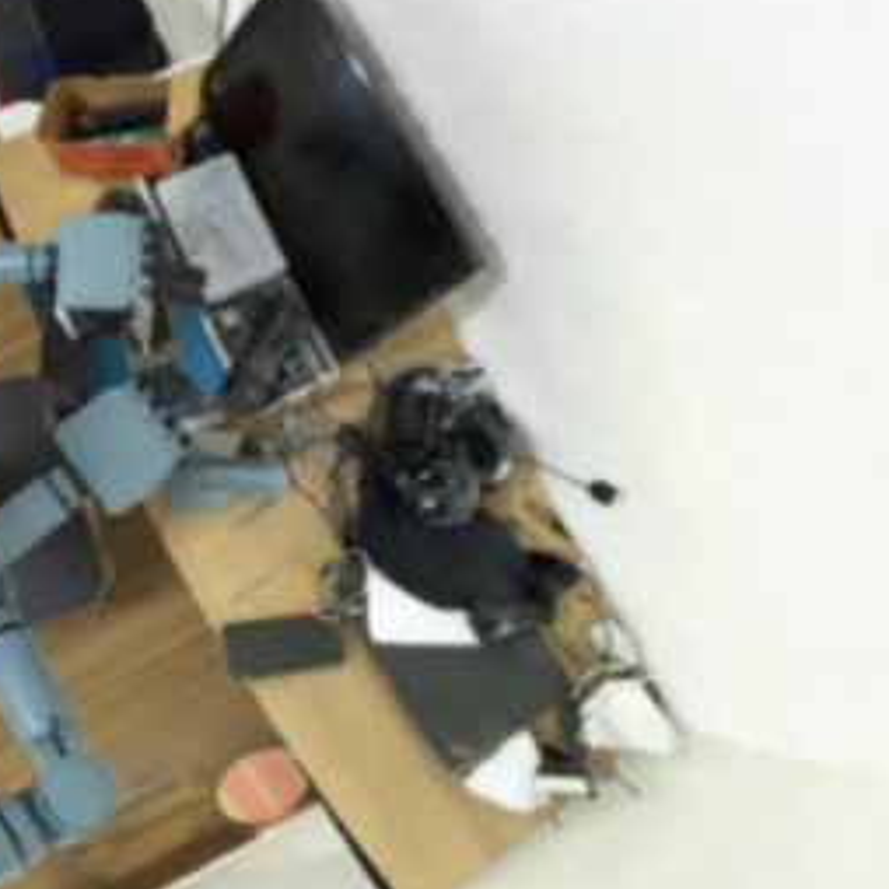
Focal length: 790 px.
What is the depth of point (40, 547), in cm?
129.8
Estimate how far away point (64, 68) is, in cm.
109.1
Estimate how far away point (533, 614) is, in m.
1.034
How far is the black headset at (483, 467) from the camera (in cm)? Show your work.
Actual size ≈ 14.0 cm
Endpoints: (445, 524), (507, 434)
Size in the image = sqrt((507 - 445)^2 + (524 - 434)^2) = 109 px
Depth = focal length * actual size / size in the image = 790 * 14.0 / 109 = 101.5 cm
